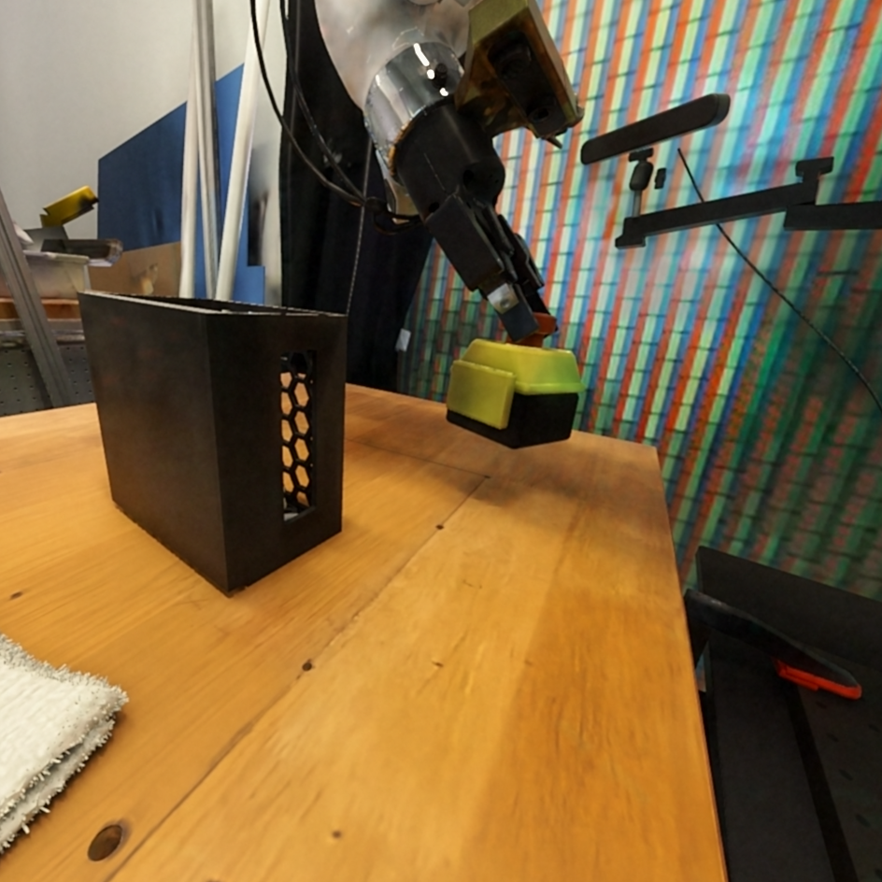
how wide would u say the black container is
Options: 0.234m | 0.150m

0.150m

